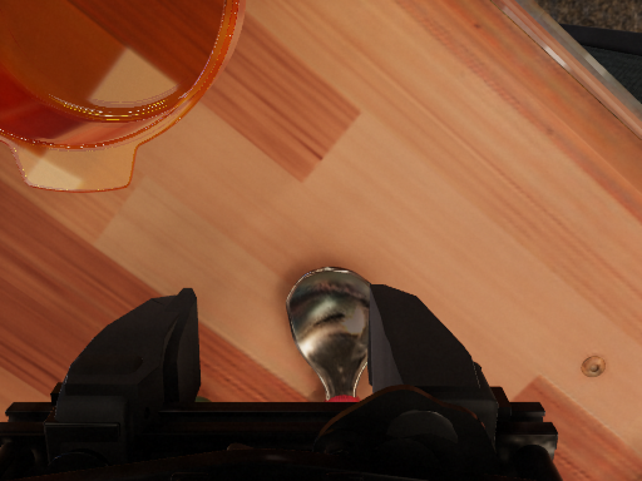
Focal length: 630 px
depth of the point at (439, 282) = 21.2 cm
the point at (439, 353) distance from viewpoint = 11.6 cm
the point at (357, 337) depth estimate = 21.5 cm
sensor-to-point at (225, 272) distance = 21.1 cm
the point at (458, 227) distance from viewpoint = 20.5 cm
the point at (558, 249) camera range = 20.7 cm
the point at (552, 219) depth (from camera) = 20.4 cm
